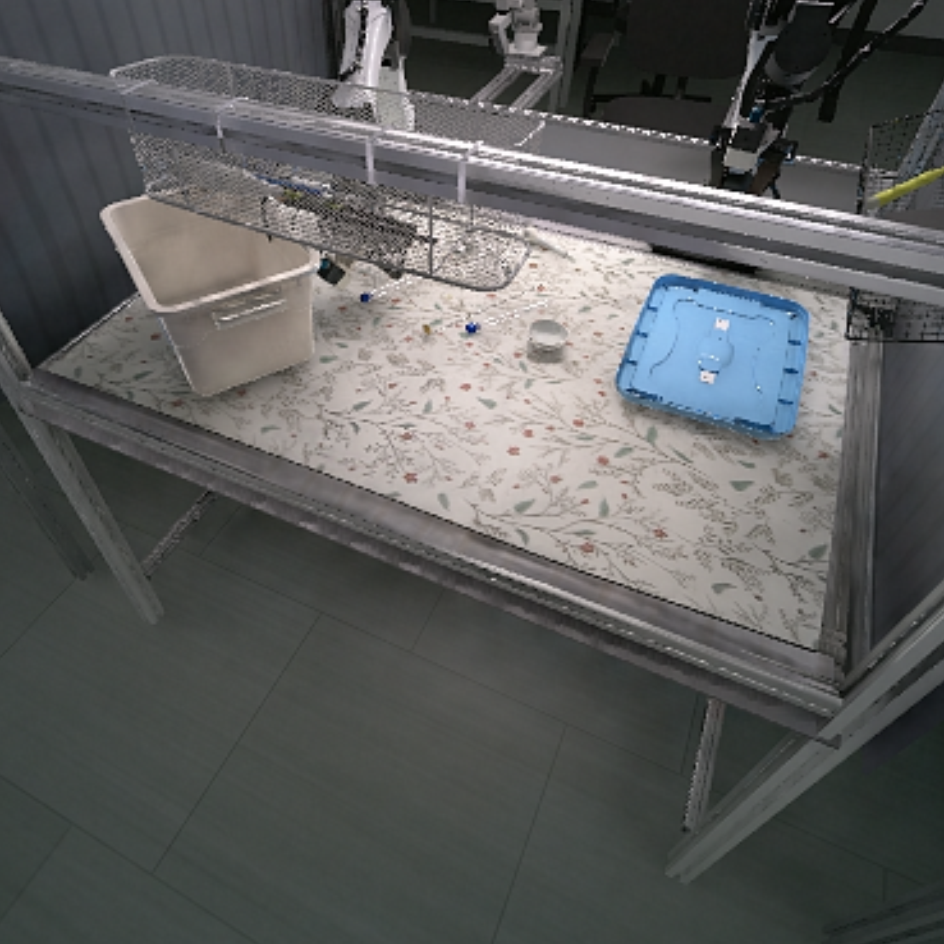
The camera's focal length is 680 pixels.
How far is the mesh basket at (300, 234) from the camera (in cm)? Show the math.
Actual span ≈ 15.1 cm
Edge pixels: (306, 245), (335, 81)
Apparent span = √((335 - 306)² + (245 - 81)²) = 167 px
Depth = focal length × actual span / apparent span = 680 × 15.1 / 167 = 61.5 cm
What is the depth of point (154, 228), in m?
1.087
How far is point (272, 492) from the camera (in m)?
0.915
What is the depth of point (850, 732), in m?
0.721
